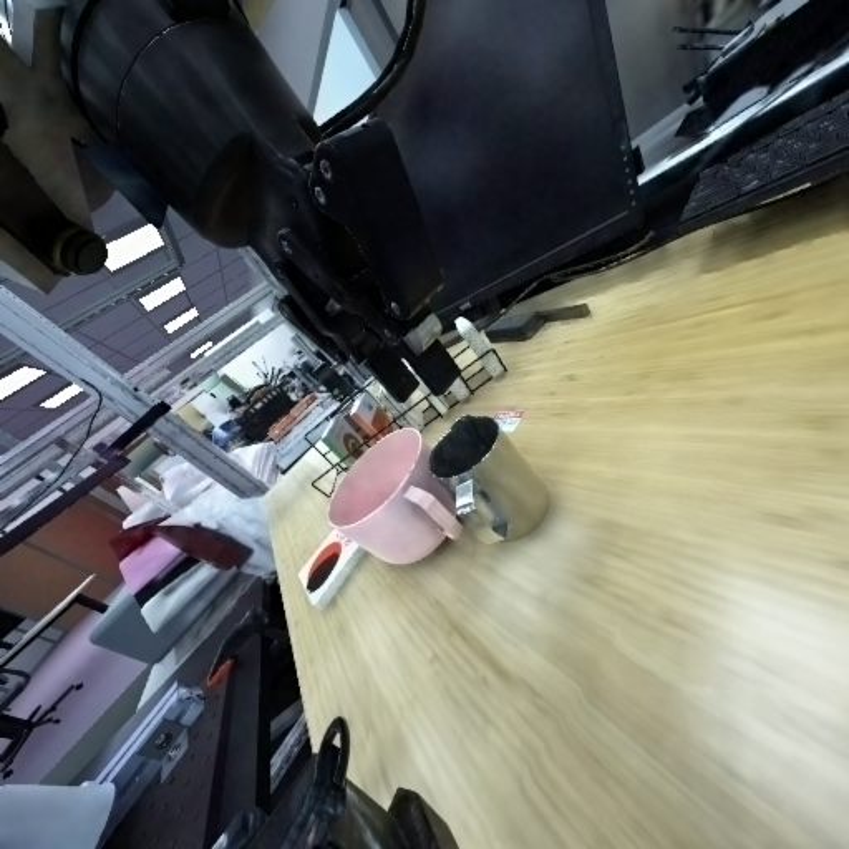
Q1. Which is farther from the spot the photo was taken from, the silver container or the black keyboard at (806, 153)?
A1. the black keyboard

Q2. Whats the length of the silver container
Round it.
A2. 4 inches

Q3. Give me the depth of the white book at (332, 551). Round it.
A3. 15 inches

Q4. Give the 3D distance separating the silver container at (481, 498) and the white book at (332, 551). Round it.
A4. 10 inches

